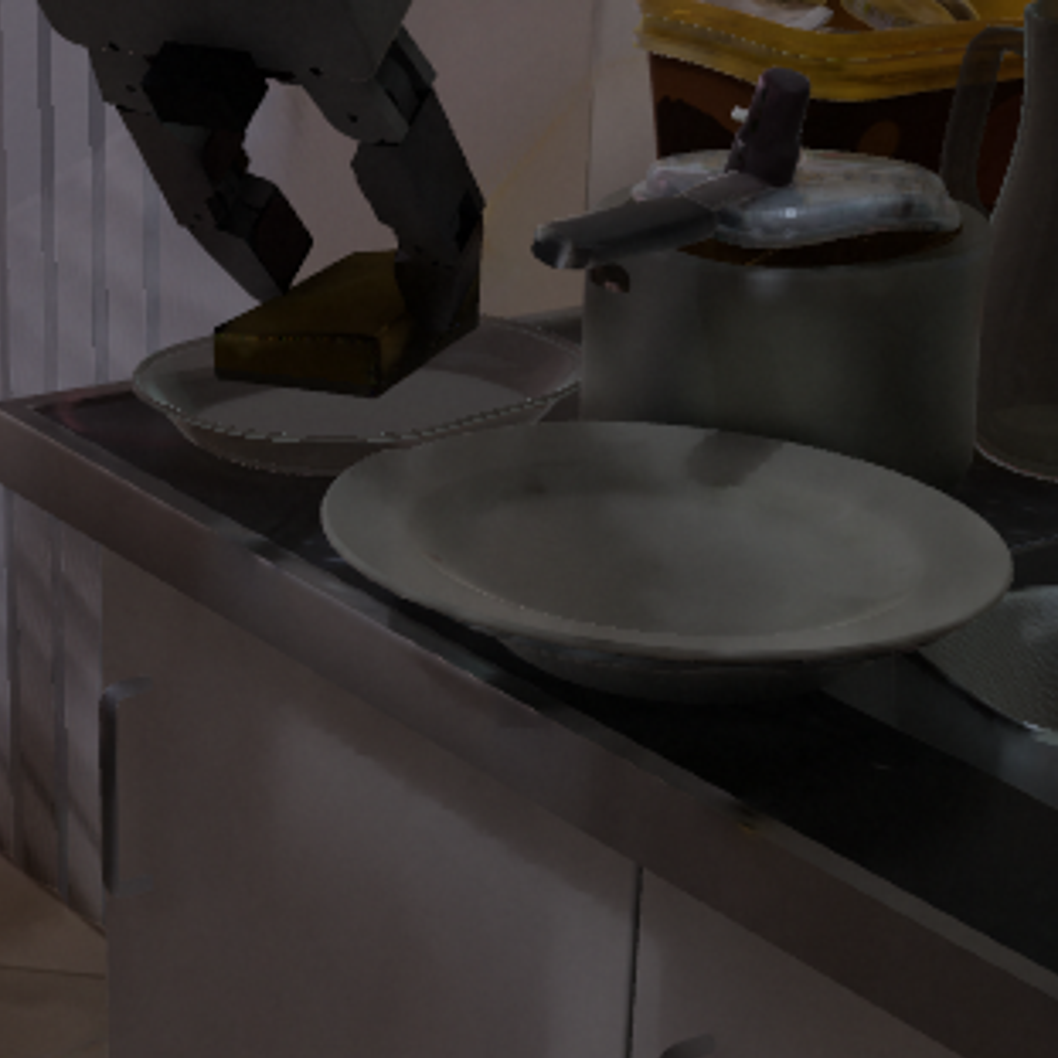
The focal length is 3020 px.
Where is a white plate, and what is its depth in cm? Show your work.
Position in the image: (760, 559)
Endpoints: (320, 513), (1013, 571)
Apparent span = √((1013 - 320)² + (571 - 513)²) = 695 px
True span ≈ 25.4 cm
Depth = focal length × true span / apparent span = 3020 × 25.4 / 695 = 110.4 cm
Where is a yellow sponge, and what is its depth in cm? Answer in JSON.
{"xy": [358, 338], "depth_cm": 128.8}
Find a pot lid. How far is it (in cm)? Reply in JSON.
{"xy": [671, 202], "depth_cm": 117.7}
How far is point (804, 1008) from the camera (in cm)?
102.9
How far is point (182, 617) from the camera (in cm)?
132.1
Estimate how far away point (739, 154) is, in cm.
122.7
